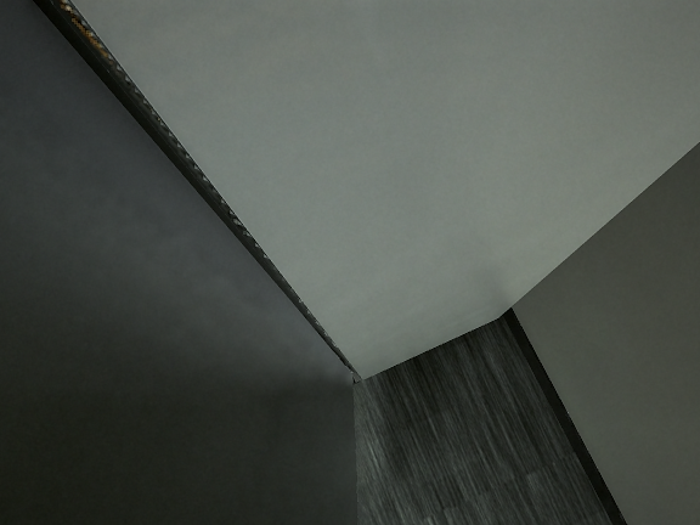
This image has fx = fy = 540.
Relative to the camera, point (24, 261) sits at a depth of 5 inches.
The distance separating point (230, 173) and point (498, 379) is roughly 60 inches.
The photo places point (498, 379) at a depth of 63 inches.
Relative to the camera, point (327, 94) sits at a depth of 7 inches.
